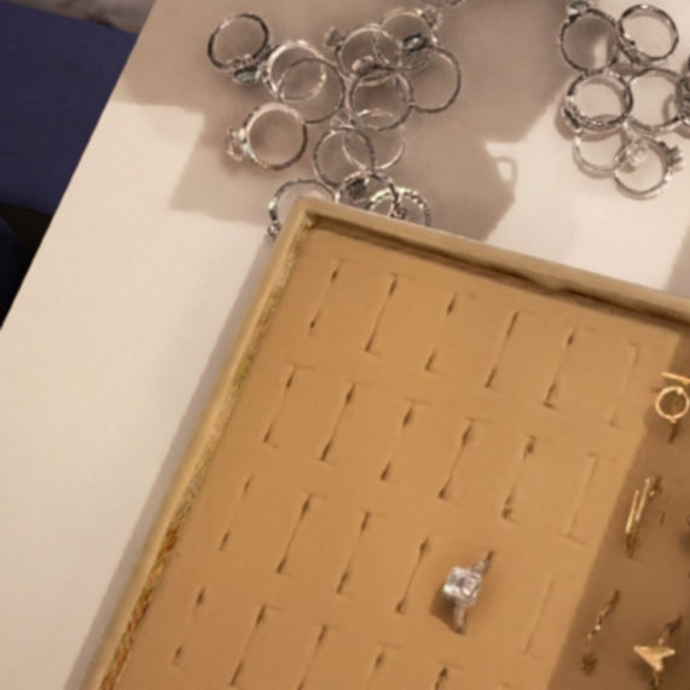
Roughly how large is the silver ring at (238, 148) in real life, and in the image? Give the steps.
True size ≈ 2.1 cm
Edge pixels: (249, 113), (289, 167)
Size in pixels = √((289 − 249)² + (167 − 113)²) = 67 px
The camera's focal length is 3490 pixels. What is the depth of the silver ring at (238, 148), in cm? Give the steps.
Distance from the camera = focal length × true size ÷ size in pixels = 3490 × 2.1 ÷ 67 = 109.4 cm
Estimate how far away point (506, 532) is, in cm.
97.9
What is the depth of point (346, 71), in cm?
106.9
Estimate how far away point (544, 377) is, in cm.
99.5
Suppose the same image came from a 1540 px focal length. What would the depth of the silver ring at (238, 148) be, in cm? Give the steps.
Distance from the camera = focal length × true size ÷ size in pixels = 1540 × 2.1 ÷ 67 = 48.3 cm
